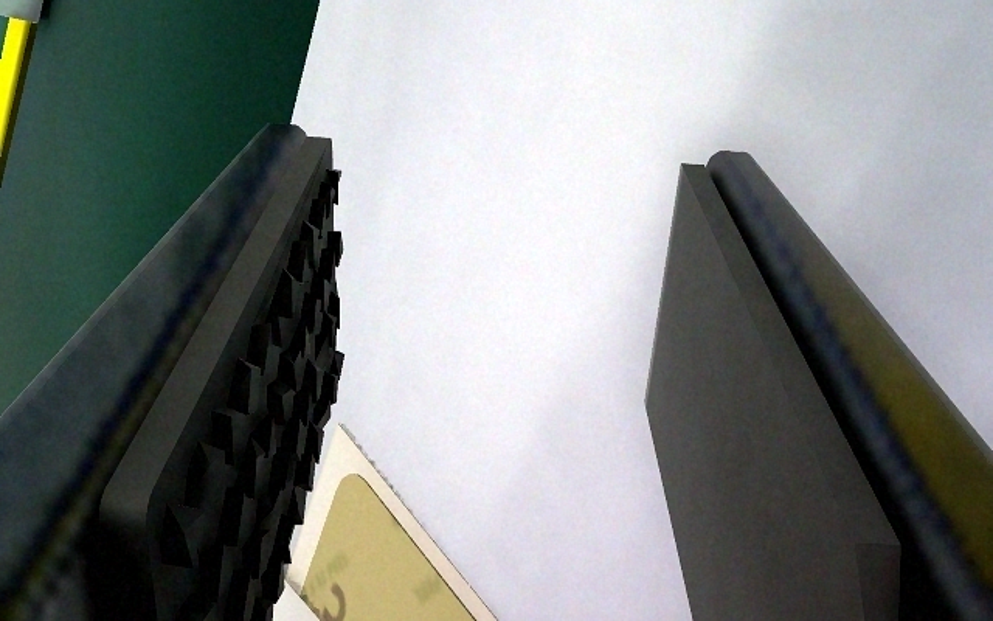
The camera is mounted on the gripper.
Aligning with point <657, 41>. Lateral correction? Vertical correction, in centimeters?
Right: 2.0 centimeters / up: 1.1 centimeters.
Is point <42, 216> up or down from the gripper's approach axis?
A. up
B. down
B
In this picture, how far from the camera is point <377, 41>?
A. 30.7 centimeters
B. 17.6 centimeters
B
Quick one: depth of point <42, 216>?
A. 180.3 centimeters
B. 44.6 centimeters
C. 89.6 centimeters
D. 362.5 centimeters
B
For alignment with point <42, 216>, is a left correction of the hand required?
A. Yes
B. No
A
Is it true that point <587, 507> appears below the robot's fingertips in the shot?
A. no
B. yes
B
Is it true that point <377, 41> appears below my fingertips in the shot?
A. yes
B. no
B
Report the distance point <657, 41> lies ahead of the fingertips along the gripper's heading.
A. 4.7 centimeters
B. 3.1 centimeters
A
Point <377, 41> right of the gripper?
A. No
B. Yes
A
